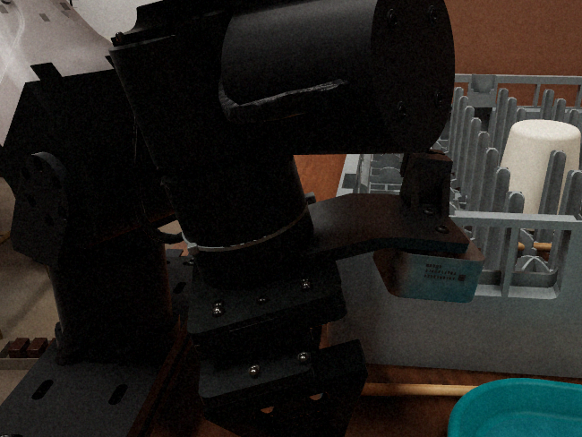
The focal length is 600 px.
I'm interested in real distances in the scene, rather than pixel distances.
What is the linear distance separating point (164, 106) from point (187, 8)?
0.037 metres

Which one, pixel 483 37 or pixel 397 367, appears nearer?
pixel 397 367

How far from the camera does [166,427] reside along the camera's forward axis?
1.080 feet

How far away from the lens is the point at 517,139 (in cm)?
51.4

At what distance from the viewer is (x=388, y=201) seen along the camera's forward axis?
29.1 cm

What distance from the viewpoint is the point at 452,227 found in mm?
270

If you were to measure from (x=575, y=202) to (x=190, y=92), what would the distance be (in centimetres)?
32.7

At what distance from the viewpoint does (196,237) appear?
0.253 meters

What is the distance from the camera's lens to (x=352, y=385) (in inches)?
9.38

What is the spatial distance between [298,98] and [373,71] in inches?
0.87

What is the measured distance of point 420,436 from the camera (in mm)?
318

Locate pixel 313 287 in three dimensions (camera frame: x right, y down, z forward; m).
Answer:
(0.009, 0.029, 0.244)

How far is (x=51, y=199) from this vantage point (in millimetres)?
271

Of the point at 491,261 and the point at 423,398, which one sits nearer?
the point at 423,398

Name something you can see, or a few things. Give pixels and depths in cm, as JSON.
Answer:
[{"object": "wooden chopstick", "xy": [454, 392], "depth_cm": 34.3}]

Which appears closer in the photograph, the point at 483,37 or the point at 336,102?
the point at 336,102

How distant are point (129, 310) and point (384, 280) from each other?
0.452ft

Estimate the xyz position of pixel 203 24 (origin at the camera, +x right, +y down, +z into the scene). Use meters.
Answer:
(-0.029, -0.065, 0.206)
